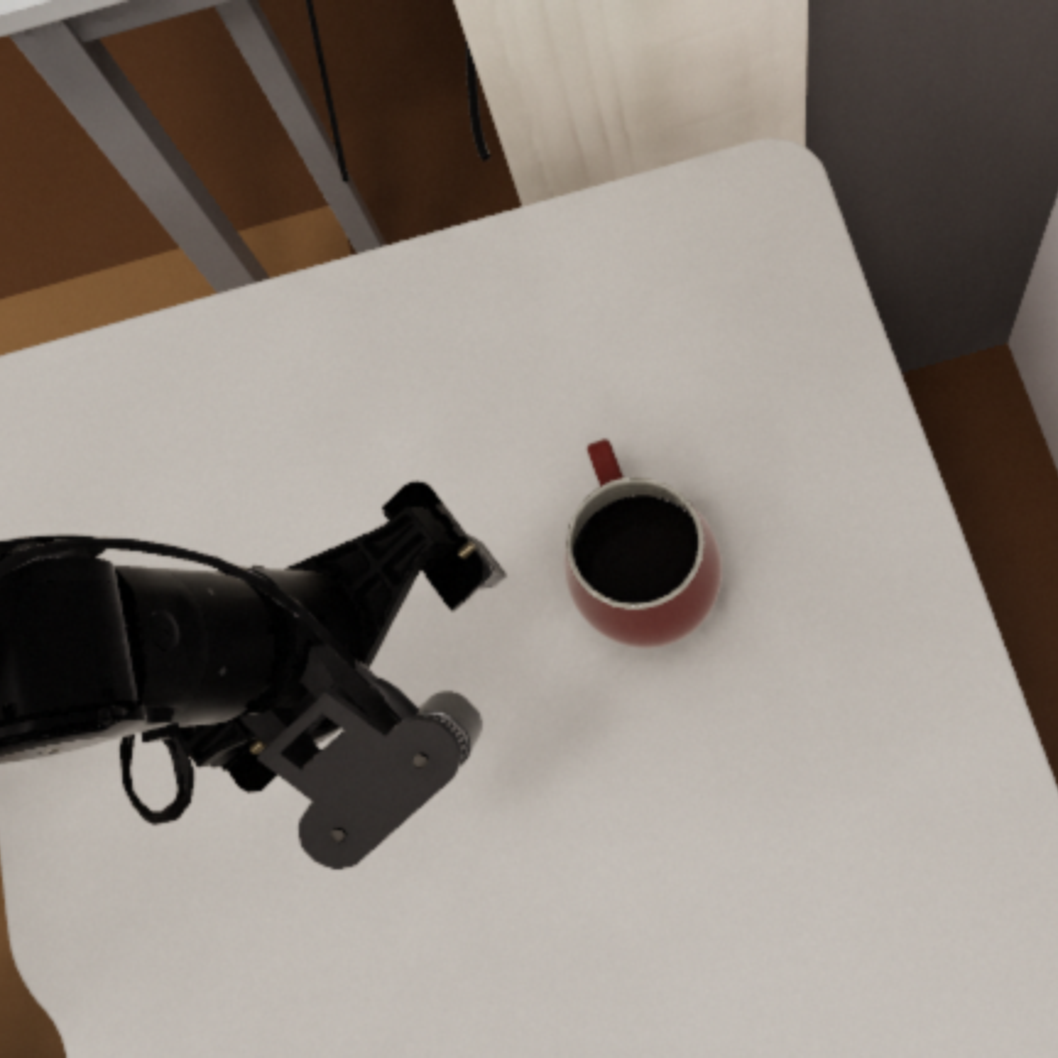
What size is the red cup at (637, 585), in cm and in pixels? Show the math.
True size ~ 9.7 cm
Opposite edges: (623, 644), (662, 482)
Size in the image = sqrt((662 - 623)**2 + (644 - 482)**2) = 167 px
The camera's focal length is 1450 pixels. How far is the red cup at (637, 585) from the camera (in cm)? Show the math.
Distance from the camera = focal length * true size / size in the image = 1450 * 9.7 / 167 = 84.2 cm
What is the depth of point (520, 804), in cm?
84.4
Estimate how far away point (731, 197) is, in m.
0.955
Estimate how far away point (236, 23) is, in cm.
127.0
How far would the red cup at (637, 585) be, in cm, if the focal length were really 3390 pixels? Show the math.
Distance from the camera = focal length * true size / size in the image = 3390 * 9.7 / 167 = 196.9 cm
